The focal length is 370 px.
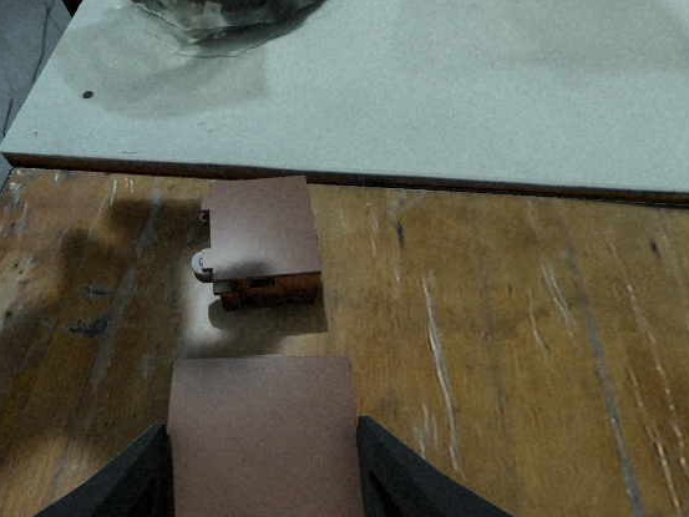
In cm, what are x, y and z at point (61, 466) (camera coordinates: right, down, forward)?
(-12.1, 9.0, 12.3)

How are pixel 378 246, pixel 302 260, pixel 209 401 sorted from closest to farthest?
pixel 209 401 → pixel 302 260 → pixel 378 246

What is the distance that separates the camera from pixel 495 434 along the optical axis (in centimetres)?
16.9

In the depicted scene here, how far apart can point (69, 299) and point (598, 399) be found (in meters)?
0.26

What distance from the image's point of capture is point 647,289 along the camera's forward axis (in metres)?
0.23

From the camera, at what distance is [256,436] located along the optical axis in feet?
0.32

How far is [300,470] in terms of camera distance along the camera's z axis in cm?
9.6

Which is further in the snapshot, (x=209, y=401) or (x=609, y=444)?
(x=609, y=444)

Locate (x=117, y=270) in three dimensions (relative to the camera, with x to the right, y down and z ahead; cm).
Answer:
(-12.5, 0.9, 18.0)

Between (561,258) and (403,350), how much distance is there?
105 mm

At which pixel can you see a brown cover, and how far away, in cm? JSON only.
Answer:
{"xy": [222, 425], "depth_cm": 9.8}

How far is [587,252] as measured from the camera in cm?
23.7

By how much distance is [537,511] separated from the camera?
0.15 meters

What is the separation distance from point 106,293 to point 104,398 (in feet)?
0.18

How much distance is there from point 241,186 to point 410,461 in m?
0.15

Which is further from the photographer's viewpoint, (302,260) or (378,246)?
(378,246)

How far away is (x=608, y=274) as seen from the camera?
9.06 inches

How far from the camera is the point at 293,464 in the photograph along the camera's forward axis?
3.80 inches
